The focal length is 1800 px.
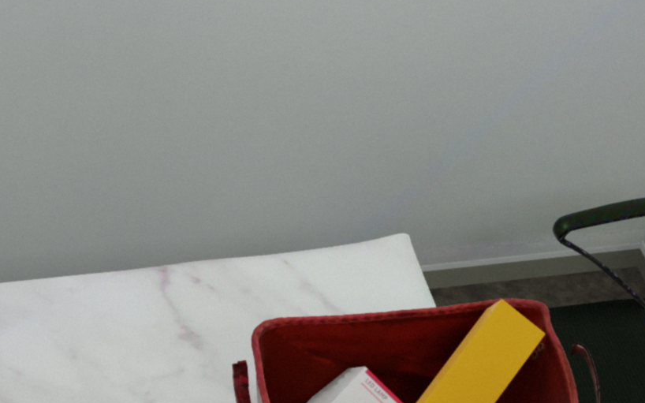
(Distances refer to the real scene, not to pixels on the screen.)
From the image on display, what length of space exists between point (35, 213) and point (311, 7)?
2.147ft

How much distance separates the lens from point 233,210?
3.472 meters

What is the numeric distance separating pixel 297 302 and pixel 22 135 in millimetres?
969

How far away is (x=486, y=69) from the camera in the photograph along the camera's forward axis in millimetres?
3396

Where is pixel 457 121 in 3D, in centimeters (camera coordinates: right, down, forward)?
(25.9, -15.4, 345.4)

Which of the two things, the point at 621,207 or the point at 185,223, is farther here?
the point at 185,223

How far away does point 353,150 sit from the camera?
11.302 ft

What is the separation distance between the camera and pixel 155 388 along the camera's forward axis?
2.345m

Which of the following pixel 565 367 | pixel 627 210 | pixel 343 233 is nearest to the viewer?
pixel 565 367

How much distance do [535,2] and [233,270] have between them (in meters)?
1.048

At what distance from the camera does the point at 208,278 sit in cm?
253.1

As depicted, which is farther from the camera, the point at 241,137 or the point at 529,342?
the point at 241,137

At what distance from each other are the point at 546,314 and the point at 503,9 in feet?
3.973

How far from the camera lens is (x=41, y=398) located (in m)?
2.323

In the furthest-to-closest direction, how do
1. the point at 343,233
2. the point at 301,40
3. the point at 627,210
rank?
the point at 343,233 > the point at 301,40 > the point at 627,210

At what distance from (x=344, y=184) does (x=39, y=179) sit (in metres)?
0.585

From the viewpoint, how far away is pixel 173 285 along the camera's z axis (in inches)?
99.13

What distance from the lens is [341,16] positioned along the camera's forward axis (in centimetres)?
326.4

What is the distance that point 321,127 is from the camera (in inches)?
133.79

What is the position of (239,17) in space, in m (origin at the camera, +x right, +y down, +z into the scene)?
(-0.149, -0.328, 3.222)

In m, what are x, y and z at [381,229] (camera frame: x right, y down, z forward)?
(0.117, 0.055, 3.572)

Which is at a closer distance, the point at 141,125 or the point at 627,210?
the point at 627,210

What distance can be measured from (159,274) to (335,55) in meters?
0.895
